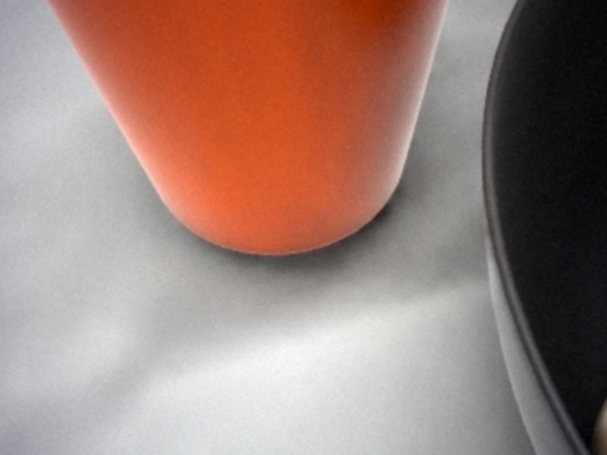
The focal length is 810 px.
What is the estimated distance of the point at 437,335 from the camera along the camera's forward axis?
0.528 feet

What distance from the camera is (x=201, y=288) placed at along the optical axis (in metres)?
0.17

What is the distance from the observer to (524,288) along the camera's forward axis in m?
0.13

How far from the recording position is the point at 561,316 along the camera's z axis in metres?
0.14

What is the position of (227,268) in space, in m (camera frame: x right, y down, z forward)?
(-0.016, 0.009, 0.172)

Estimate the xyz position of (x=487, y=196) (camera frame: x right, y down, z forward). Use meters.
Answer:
(0.022, -0.004, 0.097)

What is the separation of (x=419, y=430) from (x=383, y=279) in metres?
0.03

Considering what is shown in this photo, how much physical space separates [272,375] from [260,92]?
0.204 ft

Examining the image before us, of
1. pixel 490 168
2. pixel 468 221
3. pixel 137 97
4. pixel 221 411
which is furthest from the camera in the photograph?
pixel 468 221

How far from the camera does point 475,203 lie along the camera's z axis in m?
0.18

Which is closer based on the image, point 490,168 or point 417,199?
point 490,168

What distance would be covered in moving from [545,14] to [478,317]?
0.06m

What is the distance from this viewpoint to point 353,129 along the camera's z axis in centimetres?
13.5

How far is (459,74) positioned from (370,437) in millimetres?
97

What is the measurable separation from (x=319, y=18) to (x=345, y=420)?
78mm

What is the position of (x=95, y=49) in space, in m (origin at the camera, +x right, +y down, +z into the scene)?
(-0.031, -0.027, 0.123)

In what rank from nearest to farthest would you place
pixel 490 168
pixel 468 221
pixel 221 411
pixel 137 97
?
pixel 490 168, pixel 137 97, pixel 221 411, pixel 468 221

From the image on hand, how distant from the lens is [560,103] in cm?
14.5

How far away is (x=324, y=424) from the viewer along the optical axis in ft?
0.50

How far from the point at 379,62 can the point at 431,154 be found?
0.07 metres

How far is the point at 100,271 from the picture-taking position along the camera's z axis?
17.4 cm

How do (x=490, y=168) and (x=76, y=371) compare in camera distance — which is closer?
(x=490, y=168)

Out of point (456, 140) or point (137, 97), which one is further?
point (456, 140)
